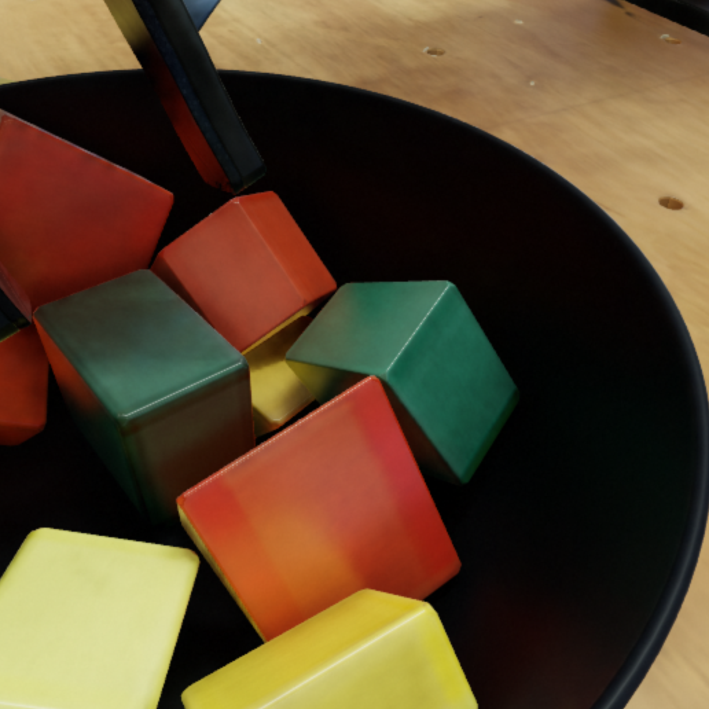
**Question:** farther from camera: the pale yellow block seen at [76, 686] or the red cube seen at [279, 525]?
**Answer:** the red cube

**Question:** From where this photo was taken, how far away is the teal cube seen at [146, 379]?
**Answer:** 0.125 m

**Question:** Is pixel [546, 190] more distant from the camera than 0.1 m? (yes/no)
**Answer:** yes

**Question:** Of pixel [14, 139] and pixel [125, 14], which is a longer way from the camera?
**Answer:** pixel [14, 139]

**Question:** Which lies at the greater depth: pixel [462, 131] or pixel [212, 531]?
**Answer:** pixel [462, 131]

